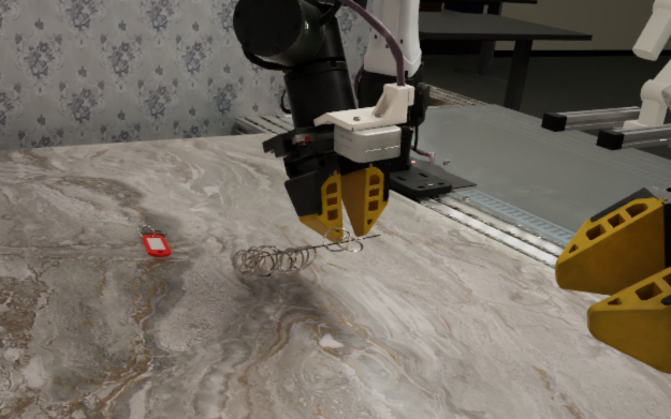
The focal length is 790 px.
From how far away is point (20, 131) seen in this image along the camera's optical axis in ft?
3.525

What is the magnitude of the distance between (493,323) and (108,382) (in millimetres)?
329

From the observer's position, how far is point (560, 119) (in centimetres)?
142.3

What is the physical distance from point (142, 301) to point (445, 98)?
109.7 cm

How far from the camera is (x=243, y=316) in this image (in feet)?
2.129

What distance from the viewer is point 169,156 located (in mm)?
1035

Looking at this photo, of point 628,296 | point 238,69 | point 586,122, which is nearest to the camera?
point 628,296

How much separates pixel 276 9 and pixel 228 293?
0.246 meters

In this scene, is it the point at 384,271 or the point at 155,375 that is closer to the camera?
the point at 155,375

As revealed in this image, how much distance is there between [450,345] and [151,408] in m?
0.248

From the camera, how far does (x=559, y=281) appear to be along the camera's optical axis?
0.406 metres

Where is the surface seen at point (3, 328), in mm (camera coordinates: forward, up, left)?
(590, -89, 248)

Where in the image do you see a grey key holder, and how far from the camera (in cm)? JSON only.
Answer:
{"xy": [271, 247], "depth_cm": 65.9}

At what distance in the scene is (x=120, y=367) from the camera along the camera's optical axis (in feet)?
1.834

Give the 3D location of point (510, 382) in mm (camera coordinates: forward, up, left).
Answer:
(599, -131, -133)

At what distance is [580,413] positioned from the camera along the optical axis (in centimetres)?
57.0

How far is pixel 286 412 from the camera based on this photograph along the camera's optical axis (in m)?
0.530

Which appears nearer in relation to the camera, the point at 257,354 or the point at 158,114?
the point at 257,354
